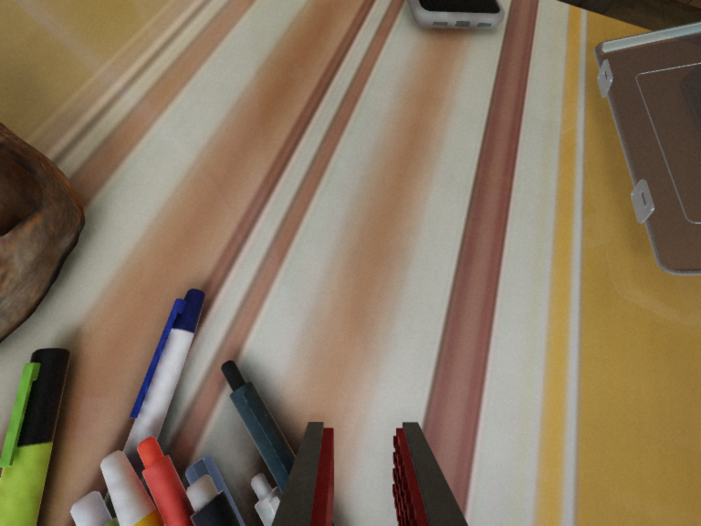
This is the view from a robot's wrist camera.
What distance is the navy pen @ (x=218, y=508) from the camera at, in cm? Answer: The camera is separated from the navy pen @ (x=218, y=508) by 10.1 cm.
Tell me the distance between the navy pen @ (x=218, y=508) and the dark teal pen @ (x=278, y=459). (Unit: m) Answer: distance from the navy pen @ (x=218, y=508) to the dark teal pen @ (x=278, y=459) is roughly 0.022 m
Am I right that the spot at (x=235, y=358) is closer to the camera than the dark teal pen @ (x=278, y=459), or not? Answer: Nope
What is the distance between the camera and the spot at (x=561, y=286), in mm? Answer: The spot at (x=561, y=286) has a depth from the camera of 169 mm.
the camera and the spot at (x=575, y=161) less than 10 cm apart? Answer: Nope
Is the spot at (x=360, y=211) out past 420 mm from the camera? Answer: Nope
